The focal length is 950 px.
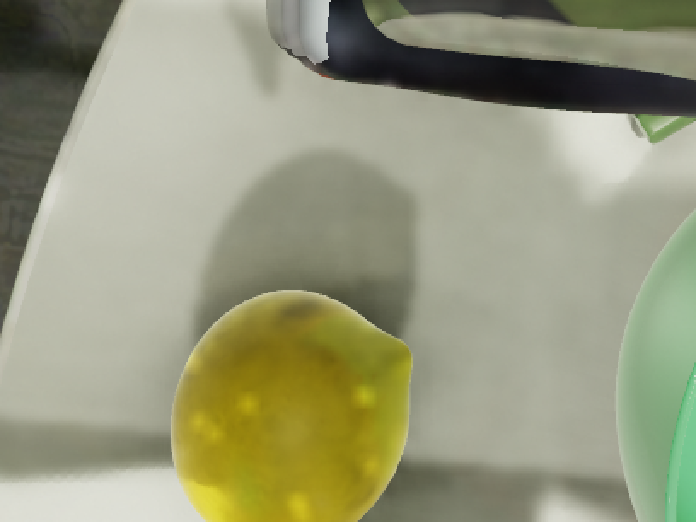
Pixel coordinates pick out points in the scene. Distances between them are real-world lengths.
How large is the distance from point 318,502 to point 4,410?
3.48 inches

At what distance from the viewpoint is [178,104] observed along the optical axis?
0.229 m

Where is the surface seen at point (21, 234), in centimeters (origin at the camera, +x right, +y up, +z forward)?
(-32.4, 2.6, 96.5)

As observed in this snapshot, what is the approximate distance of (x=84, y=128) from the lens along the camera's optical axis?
0.228m

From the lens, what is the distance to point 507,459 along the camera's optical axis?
26.1 centimetres

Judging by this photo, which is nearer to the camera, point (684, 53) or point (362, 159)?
point (684, 53)

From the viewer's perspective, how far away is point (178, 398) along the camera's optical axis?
0.696 feet

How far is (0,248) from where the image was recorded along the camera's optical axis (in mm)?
965

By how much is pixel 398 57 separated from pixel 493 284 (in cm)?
17.5

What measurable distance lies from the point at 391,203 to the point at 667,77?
0.161 m

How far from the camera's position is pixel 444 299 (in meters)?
0.249

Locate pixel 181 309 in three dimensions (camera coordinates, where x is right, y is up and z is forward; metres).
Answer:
(-0.041, -0.012, 0.240)

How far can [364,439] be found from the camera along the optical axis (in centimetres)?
20.0

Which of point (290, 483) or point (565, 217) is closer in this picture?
point (290, 483)

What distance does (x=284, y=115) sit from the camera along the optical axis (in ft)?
0.764

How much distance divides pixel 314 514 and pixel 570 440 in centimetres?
9.2

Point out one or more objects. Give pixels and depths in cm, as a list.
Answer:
- yellow lemon (251, 440): 19.6 cm

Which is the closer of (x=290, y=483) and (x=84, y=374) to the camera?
(x=290, y=483)
